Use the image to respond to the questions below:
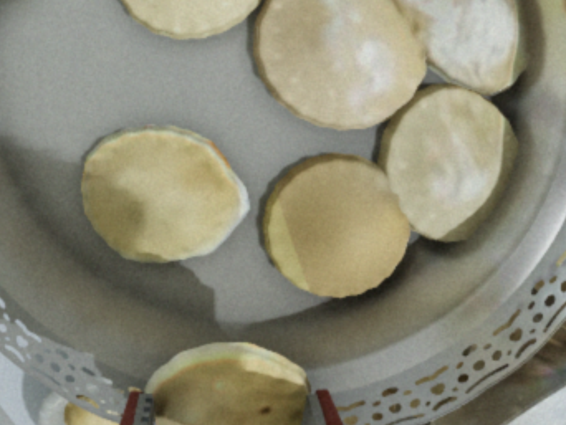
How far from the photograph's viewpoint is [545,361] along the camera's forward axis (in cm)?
19.3

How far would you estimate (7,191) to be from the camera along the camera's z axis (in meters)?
0.135

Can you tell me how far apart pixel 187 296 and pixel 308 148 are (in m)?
0.071

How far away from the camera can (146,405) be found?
0.103 m

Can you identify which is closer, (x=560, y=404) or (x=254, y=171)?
(x=254, y=171)

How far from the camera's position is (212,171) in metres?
0.134

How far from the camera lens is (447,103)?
0.413ft

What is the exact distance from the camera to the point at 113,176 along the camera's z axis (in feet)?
0.432

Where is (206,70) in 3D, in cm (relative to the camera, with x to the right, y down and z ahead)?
(-2.4, -4.7, 12.9)

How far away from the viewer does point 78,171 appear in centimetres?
13.8

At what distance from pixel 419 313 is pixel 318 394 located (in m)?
0.046

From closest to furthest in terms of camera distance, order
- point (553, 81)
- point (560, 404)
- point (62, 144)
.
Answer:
point (553, 81)
point (62, 144)
point (560, 404)

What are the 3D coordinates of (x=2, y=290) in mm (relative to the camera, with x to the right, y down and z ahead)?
(-106, 28, 131)

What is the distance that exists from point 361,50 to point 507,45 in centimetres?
5.2

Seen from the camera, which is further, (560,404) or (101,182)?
(560,404)

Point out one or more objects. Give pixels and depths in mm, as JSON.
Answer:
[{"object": "silver serving dish", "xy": [28, 43], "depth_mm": 125}, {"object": "yellow pastry", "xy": [220, 386], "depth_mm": 109}]

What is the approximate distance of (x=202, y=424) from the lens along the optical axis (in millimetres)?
108

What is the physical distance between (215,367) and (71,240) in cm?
8.1
